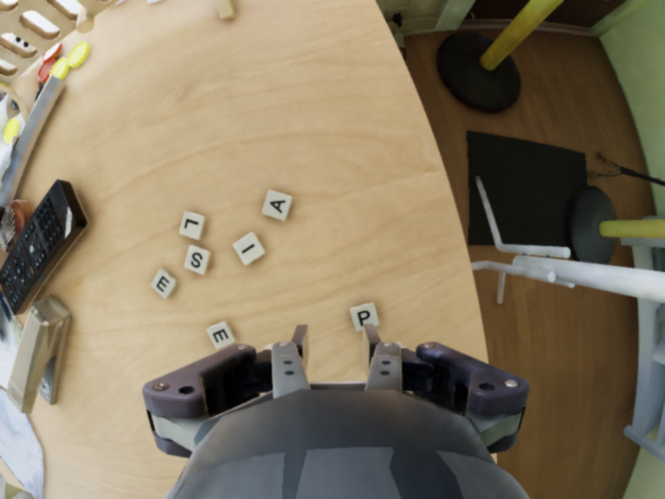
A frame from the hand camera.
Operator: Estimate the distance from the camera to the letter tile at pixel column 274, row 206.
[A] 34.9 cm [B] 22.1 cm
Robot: B
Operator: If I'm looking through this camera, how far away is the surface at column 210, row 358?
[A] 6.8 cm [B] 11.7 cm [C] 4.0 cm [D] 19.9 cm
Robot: B
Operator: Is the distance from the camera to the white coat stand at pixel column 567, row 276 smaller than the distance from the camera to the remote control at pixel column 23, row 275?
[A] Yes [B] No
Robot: B
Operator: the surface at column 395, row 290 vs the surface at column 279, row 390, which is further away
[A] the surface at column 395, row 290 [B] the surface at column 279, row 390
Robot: A
